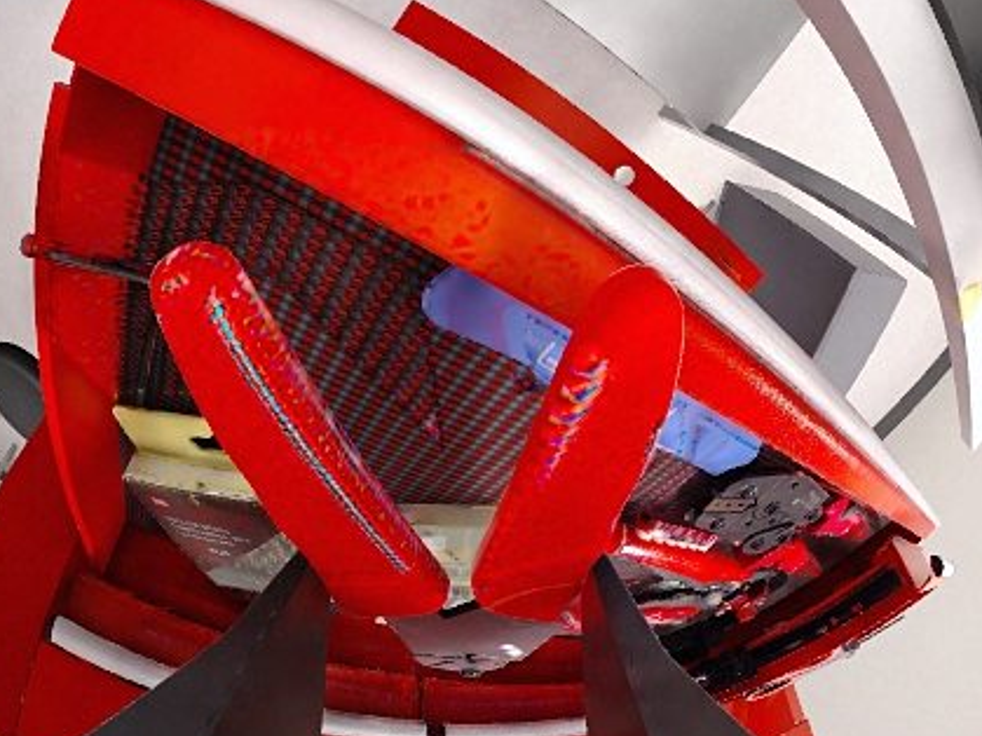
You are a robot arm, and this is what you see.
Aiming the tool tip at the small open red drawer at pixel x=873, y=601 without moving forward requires 21.3 centimetres right and 12.0 centimetres down.
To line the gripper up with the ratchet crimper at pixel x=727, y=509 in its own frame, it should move 9.5 centimetres right and 3.9 centimetres down.
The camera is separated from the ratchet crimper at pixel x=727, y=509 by 14.6 centimetres.
